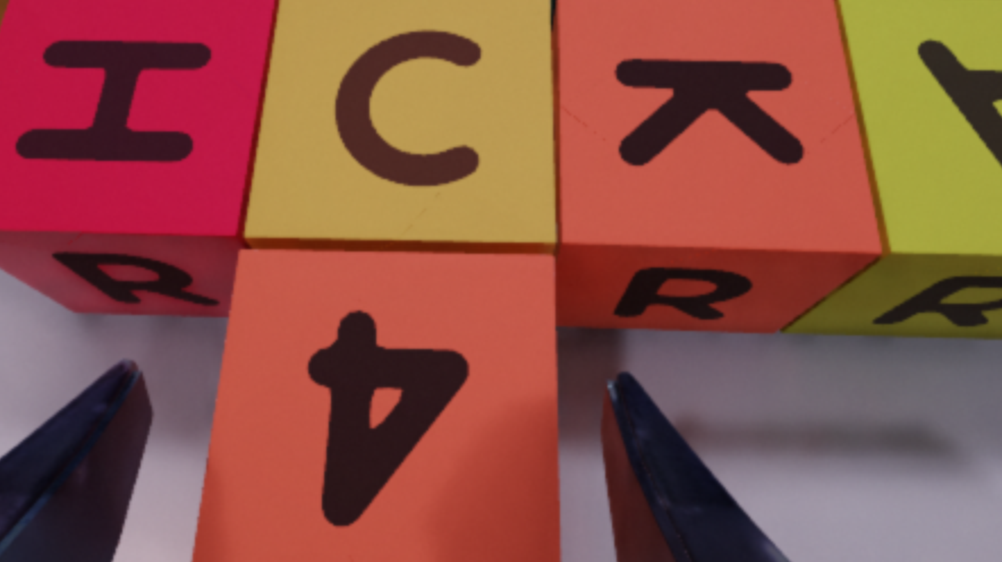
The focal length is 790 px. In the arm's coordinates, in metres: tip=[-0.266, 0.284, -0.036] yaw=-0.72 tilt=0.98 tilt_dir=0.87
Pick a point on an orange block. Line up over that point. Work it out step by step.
Orange block: at (338, 386)
Going straight down, the gripper lands at: (385, 410)
Error right in the image ≈ -0.007 m
Error up in the image ≈ 0.003 m
Image right, in the arm's axes = (cos(yaw), sin(yaw)) = (cos(-0.72), sin(-0.72)) = (0.752, -0.659)
Image up, in the arm's axes = (-sin(yaw), cos(yaw)) = (0.659, 0.752)
Move = error right × image right + error up × image up = -0.007 × (0.752, -0.659) + 0.003 × (0.659, 0.752) = (-0.003, 0.007) m
Goal = tip + move = (-0.266, 0.284) + (-0.003, 0.007) = (-0.269, 0.291) m
Length of the move = √((-0.003)² + 0.007²) = 0.008 m
Already lined up (within 0.02 m)? 0.008 < 0.02, so yes
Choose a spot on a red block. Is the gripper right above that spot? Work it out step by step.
Red block: at (153, 216)
Going straight down, the gripper lands at: (385, 410)
Error right in the image ≈ -0.039 m
Error up in the image ≈ 0.029 m
Image right, in the arm's axes = (cos(yaw), sin(yaw)) = (cos(-0.72), sin(-0.72)) = (0.752, -0.659)
Image up, in the arm's axes = (-sin(yaw), cos(yaw)) = (0.659, 0.752)
Move = error right × image right + error up × image up = -0.039 × (0.752, -0.659) + 0.029 × (0.659, 0.752) = (-0.010, 0.048) m
Goal = tip + move = (-0.266, 0.284) + (-0.010, 0.048) = (-0.276, 0.332) m
Length of the move = √((-0.010)² + 0.048²) = 0.049 m
Lined up (within 0.02 m)? 0.049 ≥ 0.02, so no
